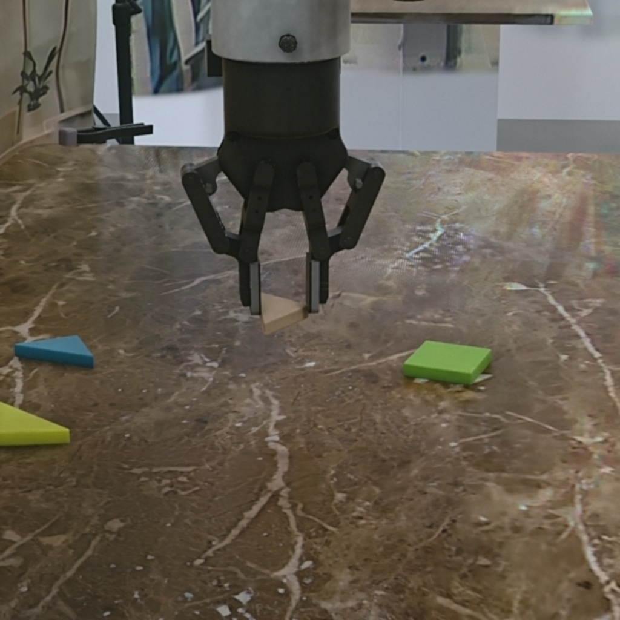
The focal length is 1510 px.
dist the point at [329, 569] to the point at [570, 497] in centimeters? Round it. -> 16
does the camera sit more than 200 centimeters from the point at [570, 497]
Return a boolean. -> False
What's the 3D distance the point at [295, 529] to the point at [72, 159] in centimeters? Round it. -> 88
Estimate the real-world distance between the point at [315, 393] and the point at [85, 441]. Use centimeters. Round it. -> 16
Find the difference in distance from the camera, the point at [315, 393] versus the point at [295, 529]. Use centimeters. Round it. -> 18
